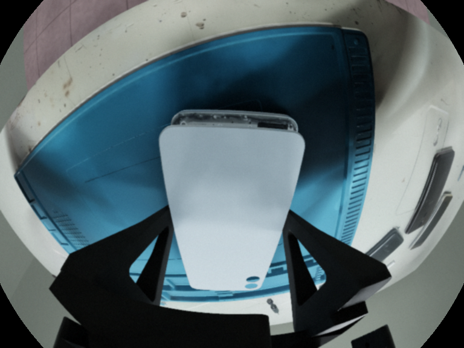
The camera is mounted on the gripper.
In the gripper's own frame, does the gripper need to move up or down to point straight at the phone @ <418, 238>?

down

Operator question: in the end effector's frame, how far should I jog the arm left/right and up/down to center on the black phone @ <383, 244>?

0.220 m right; 0.094 m down

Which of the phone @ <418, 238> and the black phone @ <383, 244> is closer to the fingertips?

black phone

